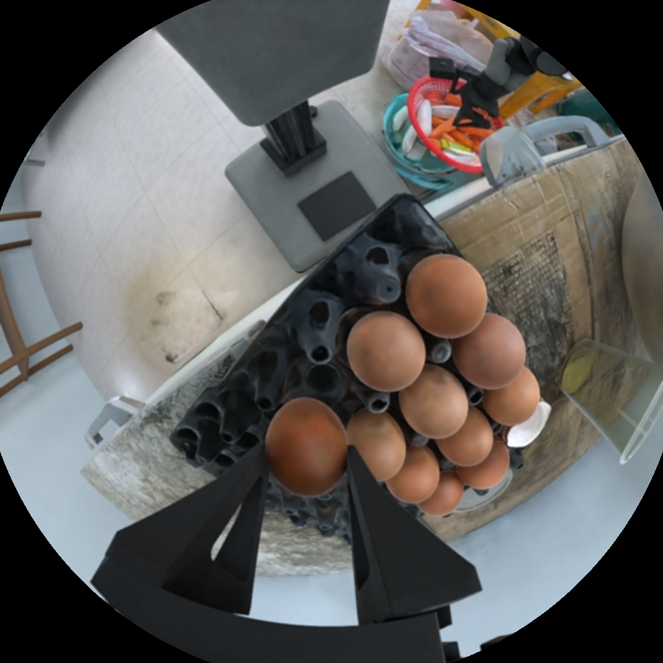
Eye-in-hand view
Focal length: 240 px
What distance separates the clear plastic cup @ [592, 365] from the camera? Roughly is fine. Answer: 6in
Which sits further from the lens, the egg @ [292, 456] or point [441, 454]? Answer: point [441, 454]
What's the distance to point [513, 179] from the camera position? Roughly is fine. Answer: 6in
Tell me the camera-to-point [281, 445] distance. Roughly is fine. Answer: 3in
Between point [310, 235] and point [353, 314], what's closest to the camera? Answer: point [353, 314]
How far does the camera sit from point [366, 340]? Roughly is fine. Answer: 4in
